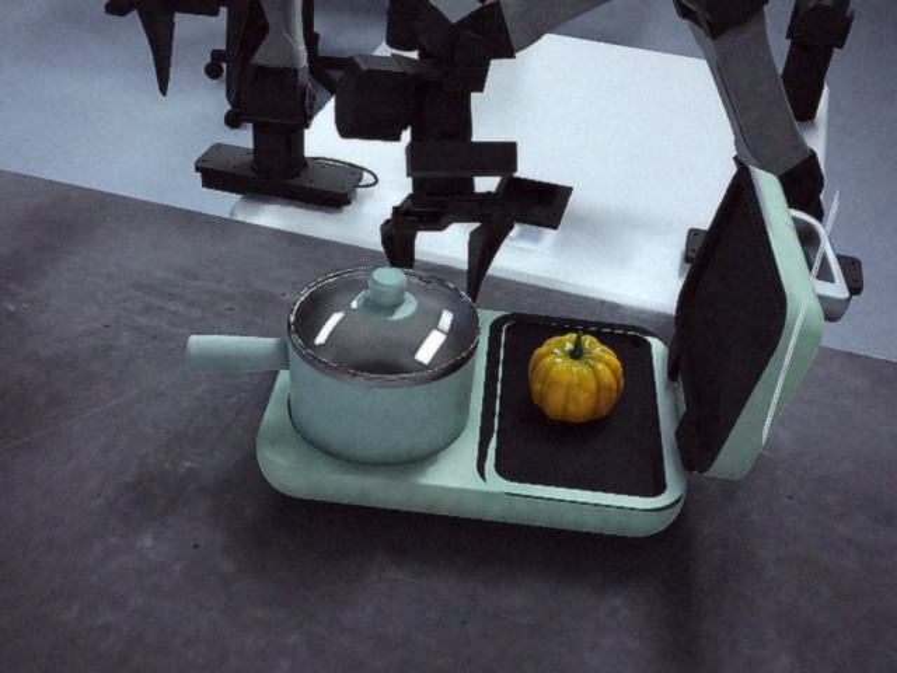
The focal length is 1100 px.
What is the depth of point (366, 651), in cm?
80.7
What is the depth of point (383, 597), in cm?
84.9
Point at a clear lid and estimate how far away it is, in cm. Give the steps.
Position in the image: (405, 304)
Endpoints: (290, 323), (480, 323)
Span in the image = 480 - 290 = 190 px
Physical span ≈ 15.5 cm
Depth = focal length * physical span / span in the image = 1100 * 15.5 / 190 = 89.7 cm
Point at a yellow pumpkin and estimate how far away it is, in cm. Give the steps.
Position in the image: (559, 375)
Endpoints: (530, 388), (622, 367)
Span in the image = sqrt((622 - 530)^2 + (388 - 367)^2) = 94 px
Physical span ≈ 8.2 cm
Depth = focal length * physical span / span in the image = 1100 * 8.2 / 94 = 96.0 cm
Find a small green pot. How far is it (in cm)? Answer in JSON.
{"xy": [363, 429], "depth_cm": 86.8}
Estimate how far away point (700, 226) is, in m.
1.349
